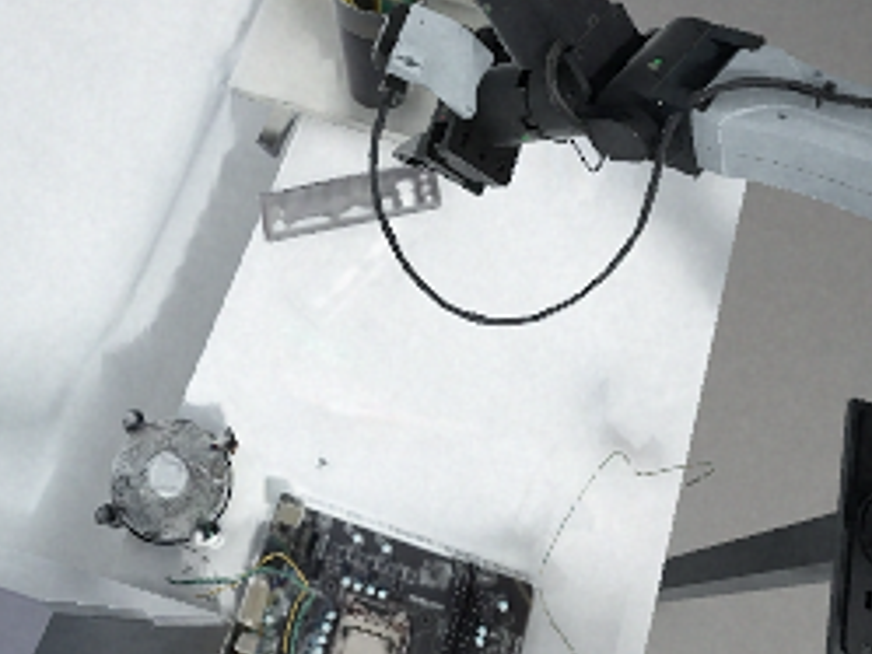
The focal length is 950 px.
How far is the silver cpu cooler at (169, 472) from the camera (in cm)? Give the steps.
Actual size ≈ 9.4 cm
Endpoints: (156, 544), (180, 420)
Size in pixels = √((180 − 156)² + (544 − 420)²) = 126 px
Distance from the camera = focal length × actual size ÷ size in pixels = 950 × 9.4 ÷ 126 = 70.9 cm
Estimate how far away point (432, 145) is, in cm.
66.9
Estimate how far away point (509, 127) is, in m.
0.642
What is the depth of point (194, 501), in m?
0.724
